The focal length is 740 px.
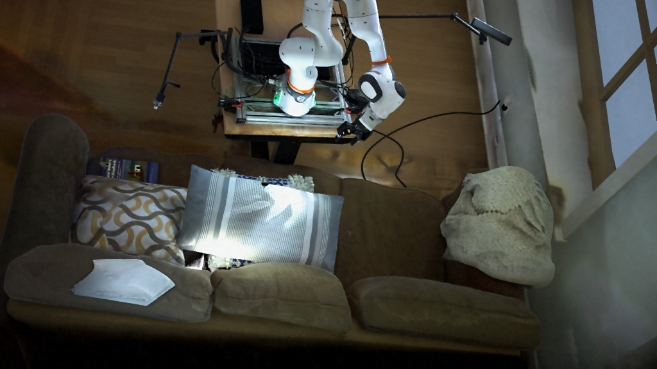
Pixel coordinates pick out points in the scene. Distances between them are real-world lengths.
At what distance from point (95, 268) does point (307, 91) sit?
1.112 metres

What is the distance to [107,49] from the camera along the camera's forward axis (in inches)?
160.62

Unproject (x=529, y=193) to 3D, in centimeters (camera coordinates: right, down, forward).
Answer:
(84.3, 3.9, 308.8)

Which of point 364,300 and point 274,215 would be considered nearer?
point 364,300

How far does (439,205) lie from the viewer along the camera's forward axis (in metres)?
3.473

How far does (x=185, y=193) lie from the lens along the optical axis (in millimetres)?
3096

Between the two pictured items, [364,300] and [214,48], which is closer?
[364,300]

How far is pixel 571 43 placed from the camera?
4.107 meters

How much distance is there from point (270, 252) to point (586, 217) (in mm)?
1391

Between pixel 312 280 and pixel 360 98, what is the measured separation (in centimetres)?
72.6

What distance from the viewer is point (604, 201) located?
3094 millimetres

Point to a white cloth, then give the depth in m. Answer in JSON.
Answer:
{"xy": [110, 283], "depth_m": 2.462}

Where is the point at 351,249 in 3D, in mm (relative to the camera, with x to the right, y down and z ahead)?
(103, 287, 3250)

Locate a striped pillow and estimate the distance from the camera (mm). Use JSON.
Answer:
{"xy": [303, 236], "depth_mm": 2948}

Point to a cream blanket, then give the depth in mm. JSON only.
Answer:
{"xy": [509, 236], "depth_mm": 3060}

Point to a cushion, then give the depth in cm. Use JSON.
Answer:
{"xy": [326, 305], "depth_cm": 265.3}

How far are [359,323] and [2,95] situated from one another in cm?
228.0

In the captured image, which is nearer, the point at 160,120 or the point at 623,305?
the point at 623,305

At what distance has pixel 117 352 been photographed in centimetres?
281.0

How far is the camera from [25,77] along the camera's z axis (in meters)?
3.862

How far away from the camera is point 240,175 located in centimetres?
318.0
